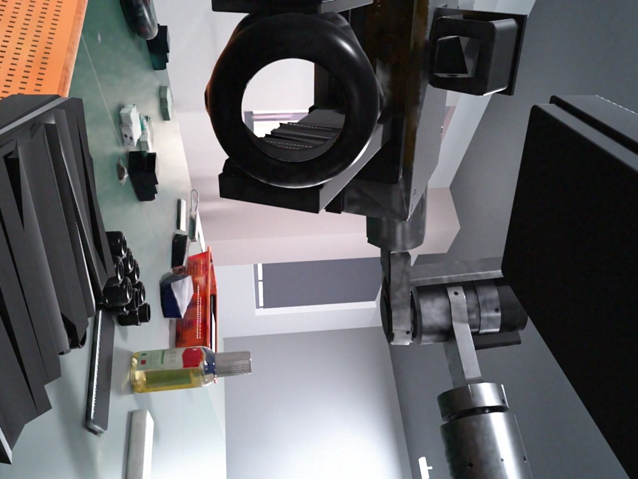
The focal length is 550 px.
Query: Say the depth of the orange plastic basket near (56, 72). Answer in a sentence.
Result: The estimated depth of the orange plastic basket near (56, 72) from the camera is 399 mm.
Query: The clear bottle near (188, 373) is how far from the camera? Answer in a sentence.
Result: In this image, the depth of the clear bottle near (188, 373) is roughly 947 mm.
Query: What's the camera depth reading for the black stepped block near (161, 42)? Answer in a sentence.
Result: The distance from the camera to the black stepped block near (161, 42) is 1280 mm.
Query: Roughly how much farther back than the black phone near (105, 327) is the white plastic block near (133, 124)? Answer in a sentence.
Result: Subtracting the depth of the black phone near (105, 327) from that of the white plastic block near (133, 124) gives 222 mm.
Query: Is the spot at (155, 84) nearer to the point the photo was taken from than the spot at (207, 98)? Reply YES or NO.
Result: NO
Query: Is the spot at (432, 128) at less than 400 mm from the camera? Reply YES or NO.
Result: YES
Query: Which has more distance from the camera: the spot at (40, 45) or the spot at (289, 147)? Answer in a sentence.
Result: Checking the spot at (289, 147) against the spot at (40, 45), the farther from the camera turns out to be the spot at (40, 45).
